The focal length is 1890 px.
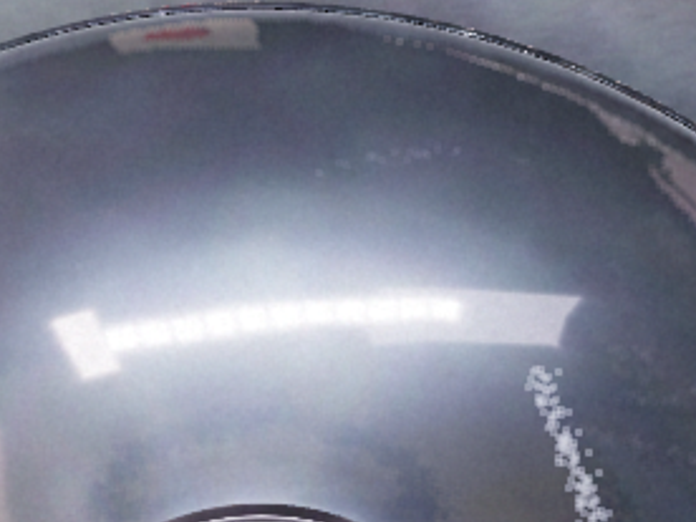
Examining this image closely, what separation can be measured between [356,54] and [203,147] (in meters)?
0.014

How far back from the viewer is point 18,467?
125 mm

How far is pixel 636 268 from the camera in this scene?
13.3 cm

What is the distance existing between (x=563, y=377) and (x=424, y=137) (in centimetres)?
2.0

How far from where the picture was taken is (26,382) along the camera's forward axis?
12.7 centimetres

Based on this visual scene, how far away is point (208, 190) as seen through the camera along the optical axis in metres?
0.133

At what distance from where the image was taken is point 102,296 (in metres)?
0.129

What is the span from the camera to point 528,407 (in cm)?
12.9

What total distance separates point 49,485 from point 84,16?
0.155ft

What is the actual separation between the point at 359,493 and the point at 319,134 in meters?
0.027

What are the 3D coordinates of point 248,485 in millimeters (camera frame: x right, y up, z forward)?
(-7, -15, 125)

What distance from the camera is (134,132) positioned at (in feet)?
0.443

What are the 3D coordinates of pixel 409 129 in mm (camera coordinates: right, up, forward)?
(4, 9, 136)

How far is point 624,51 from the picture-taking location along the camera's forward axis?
0.525 feet

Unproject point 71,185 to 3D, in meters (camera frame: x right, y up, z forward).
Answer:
(-0.020, 0.005, 0.133)

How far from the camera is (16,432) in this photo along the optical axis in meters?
0.126
